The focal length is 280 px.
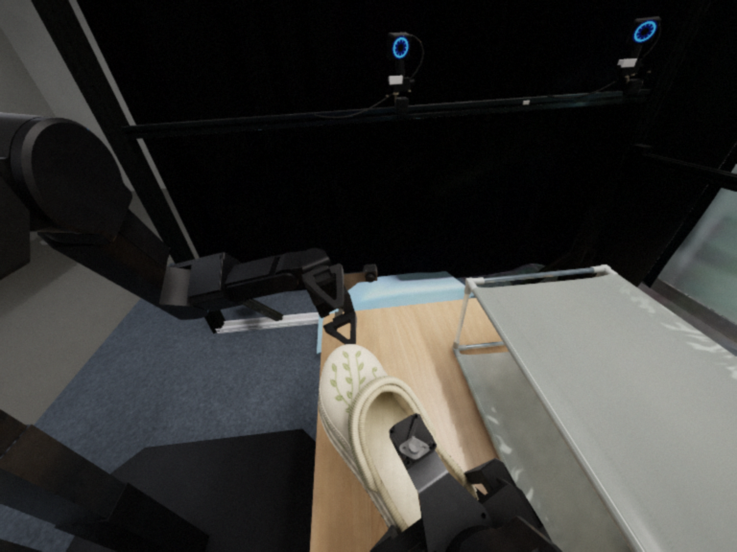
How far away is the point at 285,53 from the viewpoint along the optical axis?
1105mm

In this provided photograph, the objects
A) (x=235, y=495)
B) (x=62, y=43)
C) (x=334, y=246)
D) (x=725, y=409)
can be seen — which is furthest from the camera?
(x=334, y=246)

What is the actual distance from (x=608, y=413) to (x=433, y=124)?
132.1 centimetres

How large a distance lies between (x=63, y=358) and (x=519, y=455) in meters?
2.159

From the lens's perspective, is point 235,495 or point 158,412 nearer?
point 235,495

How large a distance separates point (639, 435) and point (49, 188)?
64.4cm

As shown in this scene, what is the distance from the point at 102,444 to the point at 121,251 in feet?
4.057

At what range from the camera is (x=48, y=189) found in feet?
0.876

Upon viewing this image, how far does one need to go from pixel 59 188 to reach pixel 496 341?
0.744m

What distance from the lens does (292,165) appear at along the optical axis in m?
1.388

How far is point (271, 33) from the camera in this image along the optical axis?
1077mm

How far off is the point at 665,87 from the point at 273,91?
1554 millimetres

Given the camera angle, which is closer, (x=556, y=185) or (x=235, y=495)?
(x=235, y=495)

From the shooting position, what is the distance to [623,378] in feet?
1.117

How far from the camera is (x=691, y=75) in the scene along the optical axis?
1.054 meters

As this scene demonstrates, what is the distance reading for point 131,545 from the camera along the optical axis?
506mm

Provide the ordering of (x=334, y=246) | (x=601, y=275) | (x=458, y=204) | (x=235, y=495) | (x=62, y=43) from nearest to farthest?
(x=601, y=275), (x=235, y=495), (x=62, y=43), (x=458, y=204), (x=334, y=246)

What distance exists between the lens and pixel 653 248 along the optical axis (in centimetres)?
116.0

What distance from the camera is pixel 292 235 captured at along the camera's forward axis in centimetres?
158.0

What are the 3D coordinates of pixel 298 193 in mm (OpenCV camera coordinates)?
(-371, -443, 1472)

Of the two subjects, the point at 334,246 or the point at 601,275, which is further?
the point at 334,246

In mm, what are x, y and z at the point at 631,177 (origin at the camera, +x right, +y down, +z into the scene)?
(1258, -470, 1318)

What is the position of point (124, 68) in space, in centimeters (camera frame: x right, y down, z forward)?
(-99.1, -84.3, 111.9)
